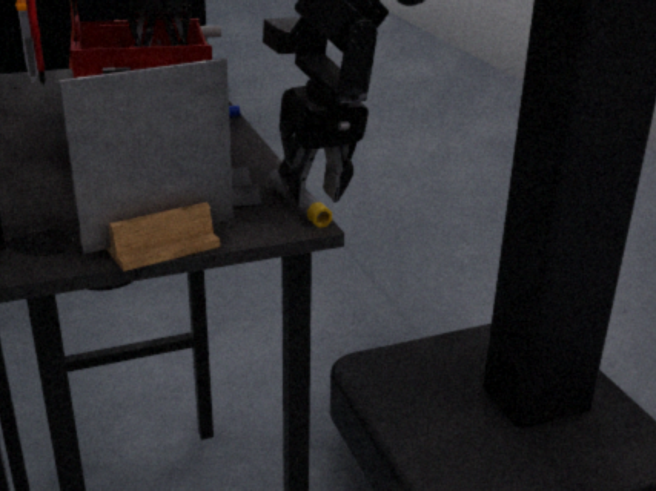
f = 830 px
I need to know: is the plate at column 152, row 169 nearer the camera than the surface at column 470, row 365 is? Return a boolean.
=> True
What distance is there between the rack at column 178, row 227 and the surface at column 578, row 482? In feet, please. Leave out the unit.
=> 3.2
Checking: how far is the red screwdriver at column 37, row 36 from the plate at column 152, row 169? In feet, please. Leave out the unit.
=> 0.6
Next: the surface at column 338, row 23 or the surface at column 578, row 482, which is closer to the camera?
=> surface at column 338, row 23
